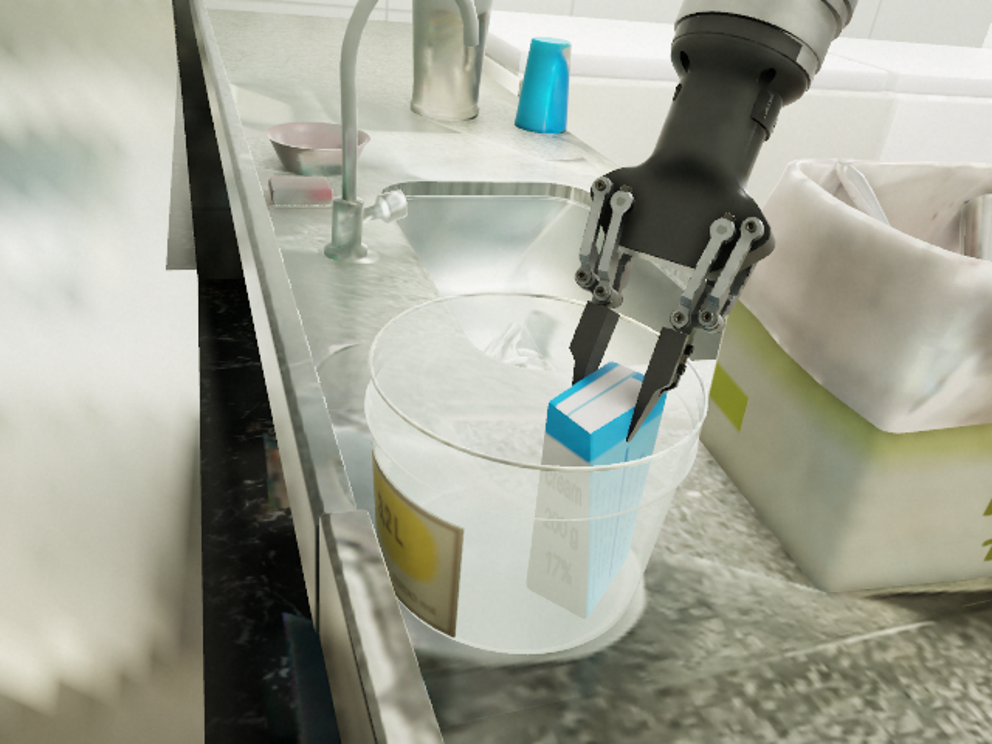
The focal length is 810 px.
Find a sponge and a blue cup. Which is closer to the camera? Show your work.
Sponge: pixel (281, 186), depth ≈ 98.1 cm
Blue cup: pixel (551, 61), depth ≈ 138.5 cm
Depths: 98.1 < 138.5
Answer: sponge
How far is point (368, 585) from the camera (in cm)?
35.5
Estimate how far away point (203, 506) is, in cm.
176.1
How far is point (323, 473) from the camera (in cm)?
43.4
